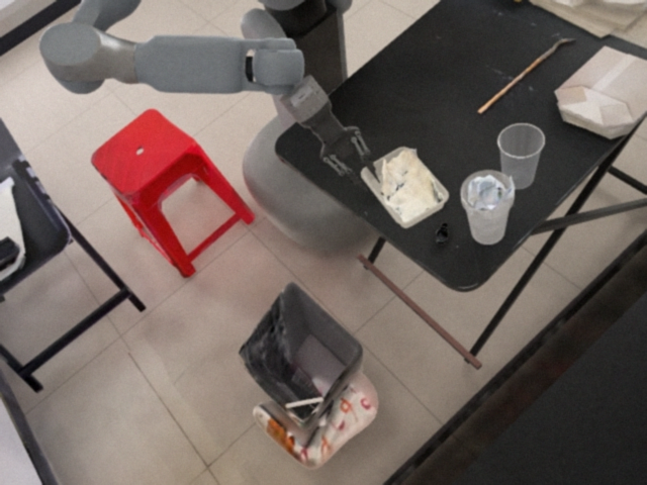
Operator: What is the width of the black lined waste bin located at (319, 358) in m?
Robot: about 0.41 m
Operator: Between the translucent rectangular plastic container located at (405, 190) and the red stool located at (166, 163), what's the distance in m?
Robot: about 0.93 m
